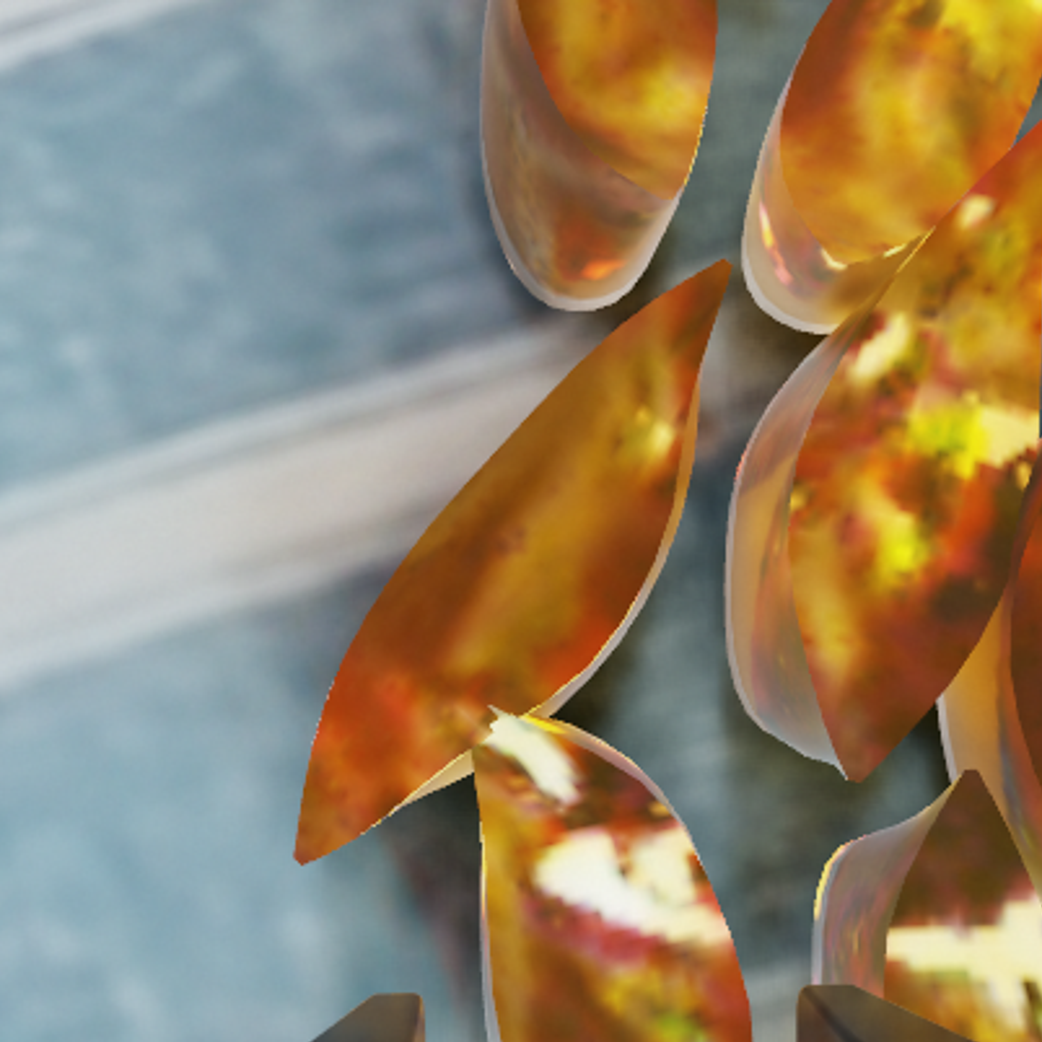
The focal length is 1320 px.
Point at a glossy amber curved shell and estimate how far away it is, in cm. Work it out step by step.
Position in the image: (628, 905)
Endpoints: (482, 980), (738, 968)
Size in pixels = sqrt((738 - 482)**2 + (980 - 968)**2) = 256 px
Physical size ~ 2.3 cm
Depth = focal length * physical size / size in pixels = 1320 * 2.3 / 256 = 11.9 cm
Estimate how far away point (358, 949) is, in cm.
14.2
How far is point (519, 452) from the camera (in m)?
0.12
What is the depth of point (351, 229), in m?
0.16
